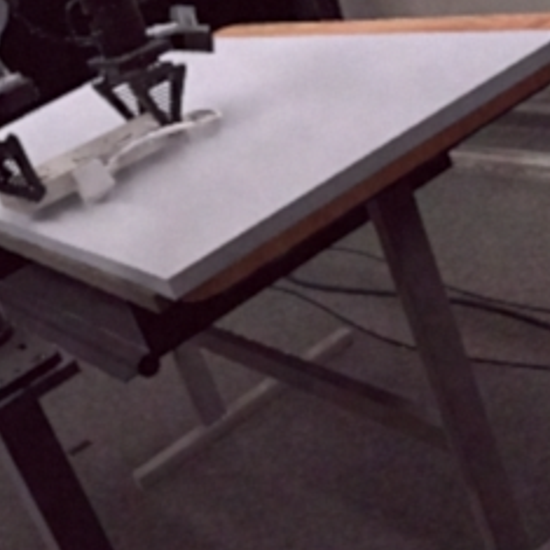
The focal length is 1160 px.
Quick check: how far is the spot at pixel (50, 47) from the spot at pixel (504, 87) (metres)?
1.79 metres
Quick check: how far is the spot at pixel (146, 136) from the spot at pixel (85, 413) (metres)?
1.03 metres
Quick check: how far is the spot at pixel (263, 335) from the spot at pixel (209, 3) (metres)?
1.09 metres
Assess if the spot at pixel (504, 87) is at a larger distance from the camera than the spot at pixel (85, 413). (Y/N)
N
For this image, determine the depth of the spot at pixel (50, 47). Measure in metres.
2.73 metres
By how much does the camera's distance to the spot at pixel (209, 3) exceed its distance to the spot at pixel (146, 136) (metres)?
1.67 metres
Nearer to camera: the spot at pixel (420, 129), or the spot at pixel (263, 335)?
The spot at pixel (420, 129)
